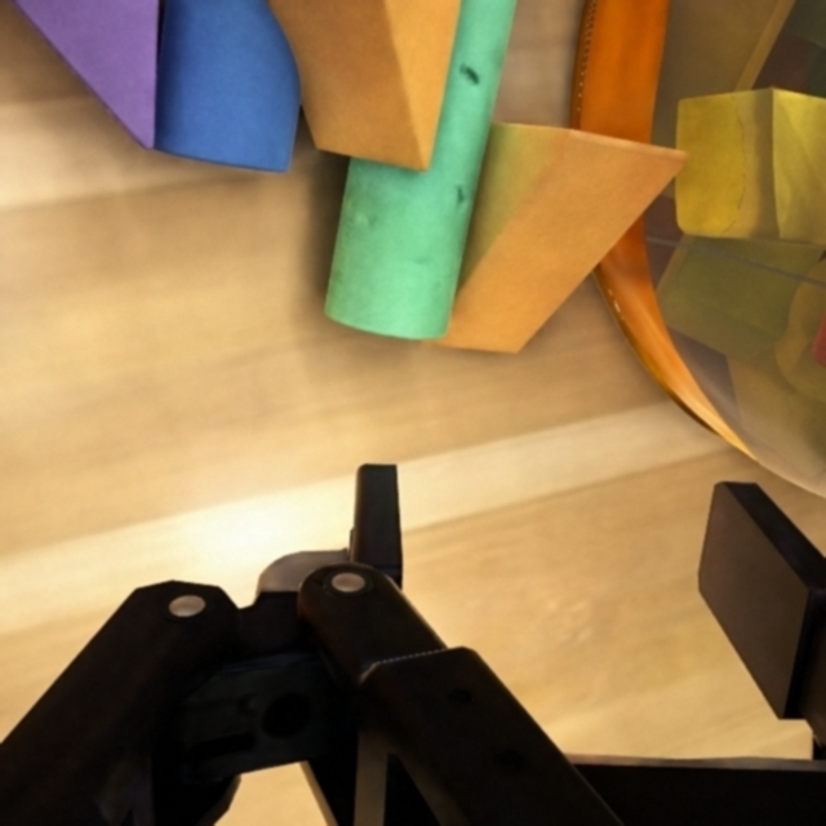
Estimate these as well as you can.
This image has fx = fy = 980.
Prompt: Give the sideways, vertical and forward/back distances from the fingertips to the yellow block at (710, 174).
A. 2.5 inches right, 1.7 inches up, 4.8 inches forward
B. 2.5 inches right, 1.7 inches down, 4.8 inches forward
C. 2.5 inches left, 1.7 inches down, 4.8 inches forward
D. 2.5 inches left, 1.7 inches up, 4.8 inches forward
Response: A

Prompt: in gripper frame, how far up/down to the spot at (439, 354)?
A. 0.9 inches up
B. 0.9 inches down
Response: B

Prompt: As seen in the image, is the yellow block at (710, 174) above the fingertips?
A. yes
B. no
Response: A

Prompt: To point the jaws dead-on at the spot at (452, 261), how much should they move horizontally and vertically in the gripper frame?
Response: 0.3 inches left, 0.7 inches up.

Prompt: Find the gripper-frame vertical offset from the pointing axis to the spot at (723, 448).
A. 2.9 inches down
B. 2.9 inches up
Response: A

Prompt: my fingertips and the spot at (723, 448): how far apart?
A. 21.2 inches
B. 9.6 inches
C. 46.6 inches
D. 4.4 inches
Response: B

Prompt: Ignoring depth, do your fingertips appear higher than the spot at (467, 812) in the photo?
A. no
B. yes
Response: B

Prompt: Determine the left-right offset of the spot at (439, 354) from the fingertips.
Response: 0.3 inches left.

